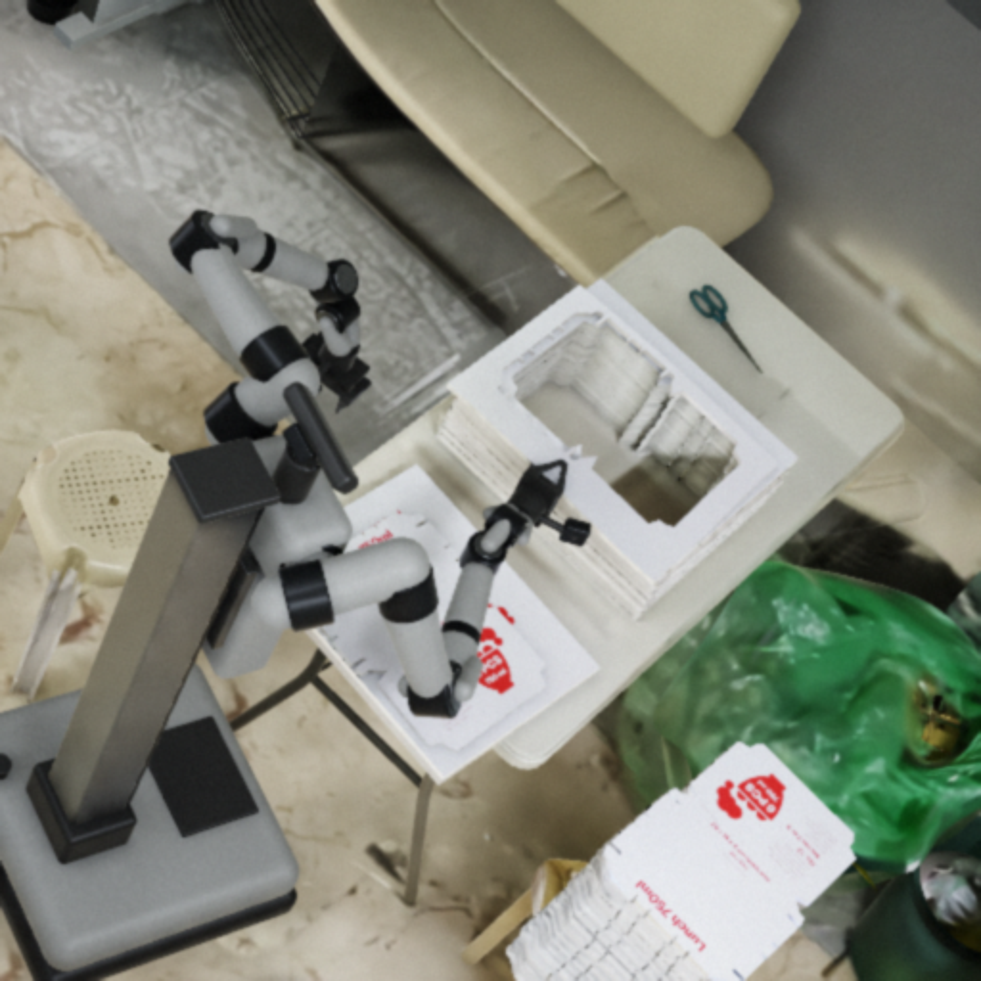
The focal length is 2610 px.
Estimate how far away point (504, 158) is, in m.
5.341
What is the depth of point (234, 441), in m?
3.661
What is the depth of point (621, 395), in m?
4.557
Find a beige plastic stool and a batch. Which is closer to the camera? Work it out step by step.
Beige plastic stool: at (96, 529), depth ≈ 449.1 cm
Batch: at (677, 859), depth ≈ 402.3 cm
Comparison: 402.3 < 449.1
Closer to the camera: batch
